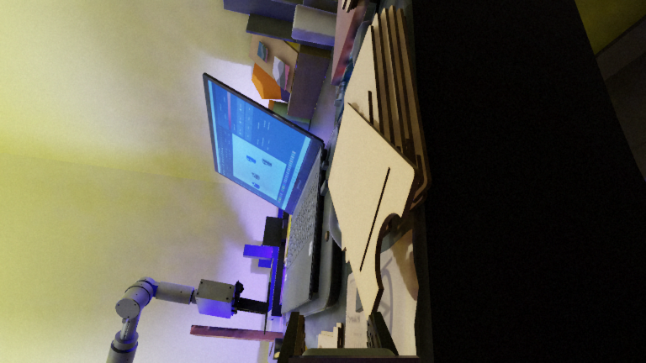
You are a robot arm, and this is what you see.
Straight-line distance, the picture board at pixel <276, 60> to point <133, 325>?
The distance is about 72.6cm.
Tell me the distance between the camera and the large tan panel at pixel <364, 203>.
21.7cm.
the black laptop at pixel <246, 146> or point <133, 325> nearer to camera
the black laptop at pixel <246, 146>
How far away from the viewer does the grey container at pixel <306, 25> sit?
About 65.3cm from the camera.
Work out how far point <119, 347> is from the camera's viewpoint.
Around 80.3cm.
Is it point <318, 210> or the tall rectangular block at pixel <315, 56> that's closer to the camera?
The closer one is point <318, 210>.
